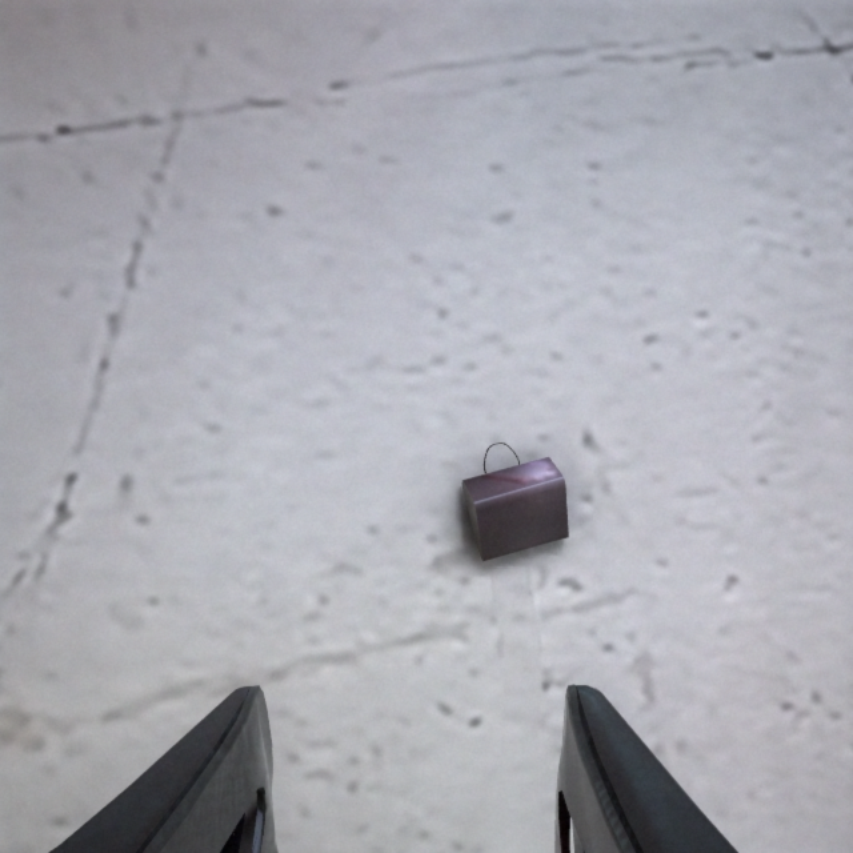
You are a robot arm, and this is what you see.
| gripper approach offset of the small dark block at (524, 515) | 2.4 inches. |
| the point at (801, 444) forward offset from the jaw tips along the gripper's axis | 3.2 inches. |
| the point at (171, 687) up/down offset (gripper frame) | Down by 1.4 inches. |
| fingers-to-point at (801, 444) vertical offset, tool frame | Up by 0.1 inches. |
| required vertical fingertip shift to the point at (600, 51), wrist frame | Up by 3.3 inches. |
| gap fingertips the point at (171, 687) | 3.0 inches. |
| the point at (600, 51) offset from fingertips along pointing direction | 4.4 inches. |
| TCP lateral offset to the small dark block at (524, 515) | Right by 0.8 inches. |
